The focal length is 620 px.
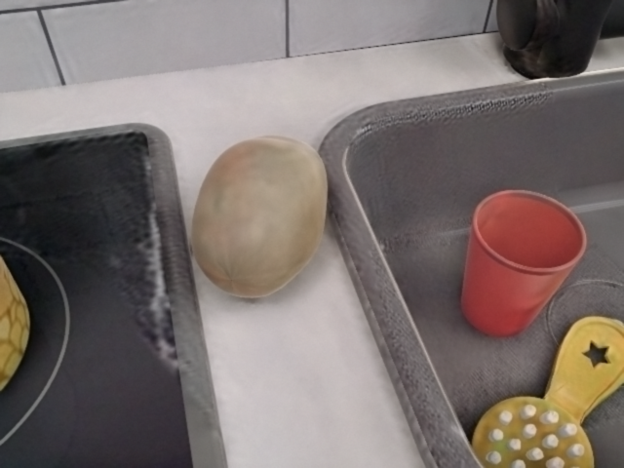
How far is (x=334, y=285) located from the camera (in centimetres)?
19.6

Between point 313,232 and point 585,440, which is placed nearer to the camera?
point 313,232

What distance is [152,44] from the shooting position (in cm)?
26.3

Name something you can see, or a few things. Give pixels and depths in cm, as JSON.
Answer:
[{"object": "beige rounded toy food", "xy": [273, 185], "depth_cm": 17.2}, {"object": "red cup", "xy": [510, 232], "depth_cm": 26.3}]

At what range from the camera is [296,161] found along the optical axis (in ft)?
0.586

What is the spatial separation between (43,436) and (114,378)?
22 mm

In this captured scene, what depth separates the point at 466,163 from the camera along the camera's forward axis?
27.8cm

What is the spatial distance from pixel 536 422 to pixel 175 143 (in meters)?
0.169

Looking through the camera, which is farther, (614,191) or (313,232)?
(614,191)

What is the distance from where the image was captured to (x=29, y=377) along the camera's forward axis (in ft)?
0.549

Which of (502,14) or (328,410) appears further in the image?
(502,14)

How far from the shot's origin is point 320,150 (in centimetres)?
23.4

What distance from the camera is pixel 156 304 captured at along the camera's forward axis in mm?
184

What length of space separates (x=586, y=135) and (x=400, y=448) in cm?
19.3

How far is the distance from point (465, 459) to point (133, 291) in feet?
0.348

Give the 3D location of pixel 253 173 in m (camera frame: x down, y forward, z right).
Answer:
(-0.017, 0.173, -0.017)

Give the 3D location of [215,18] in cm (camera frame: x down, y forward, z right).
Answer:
(-9.2, 26.2, -4.1)

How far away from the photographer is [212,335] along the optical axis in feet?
0.599
